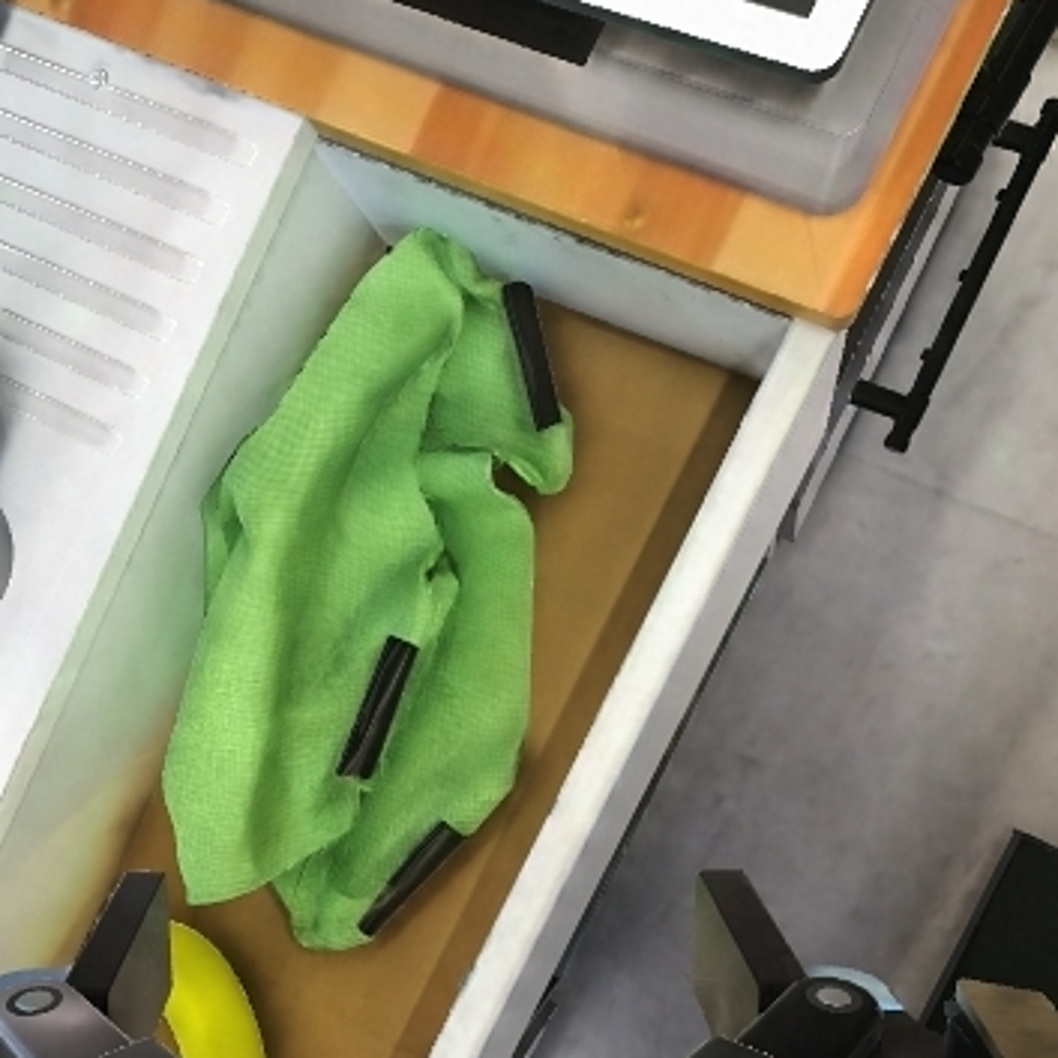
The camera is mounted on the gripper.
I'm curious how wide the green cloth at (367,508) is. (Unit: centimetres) 11.5 centimetres
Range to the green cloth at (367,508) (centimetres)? 40.5 centimetres
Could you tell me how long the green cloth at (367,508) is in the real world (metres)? 0.247 metres
